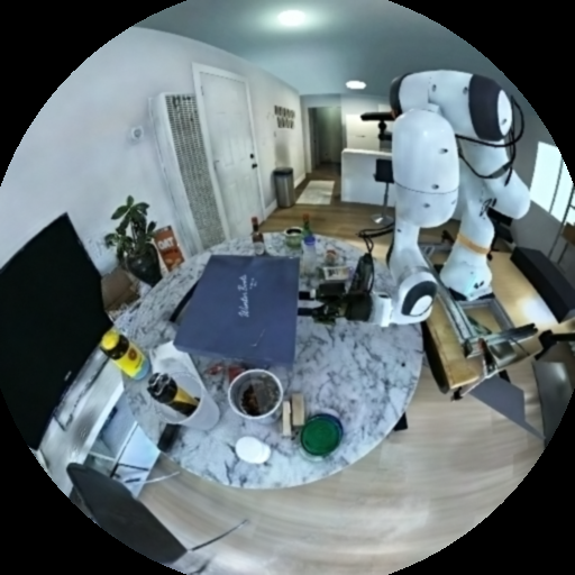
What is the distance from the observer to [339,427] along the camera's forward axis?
14.77 inches

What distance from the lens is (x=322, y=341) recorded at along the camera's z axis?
0.555m

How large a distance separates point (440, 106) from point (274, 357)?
1.732 feet

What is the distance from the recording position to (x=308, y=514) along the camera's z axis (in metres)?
0.589

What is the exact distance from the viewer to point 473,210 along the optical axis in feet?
1.225

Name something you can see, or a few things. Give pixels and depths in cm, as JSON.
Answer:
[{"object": "potted plant", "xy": [148, 268], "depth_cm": 86.5}, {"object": "black rounded block", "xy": [172, 432], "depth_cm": 35.7}]

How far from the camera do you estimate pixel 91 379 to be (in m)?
0.579

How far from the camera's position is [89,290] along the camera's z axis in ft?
2.111

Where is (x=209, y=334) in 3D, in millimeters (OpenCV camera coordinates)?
(-173, 104, 436)

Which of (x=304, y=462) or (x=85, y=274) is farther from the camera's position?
(x=85, y=274)

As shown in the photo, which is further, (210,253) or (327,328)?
(210,253)

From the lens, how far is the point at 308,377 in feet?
1.573

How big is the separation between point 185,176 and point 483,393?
1.998 meters

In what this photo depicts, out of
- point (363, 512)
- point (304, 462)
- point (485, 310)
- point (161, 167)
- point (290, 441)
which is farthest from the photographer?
point (161, 167)

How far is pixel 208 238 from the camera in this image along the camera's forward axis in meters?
1.675

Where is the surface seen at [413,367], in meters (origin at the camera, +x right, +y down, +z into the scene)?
(0.332, 0.211, 0.455)

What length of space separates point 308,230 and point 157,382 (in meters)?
0.718

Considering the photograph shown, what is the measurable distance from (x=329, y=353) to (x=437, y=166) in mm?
477
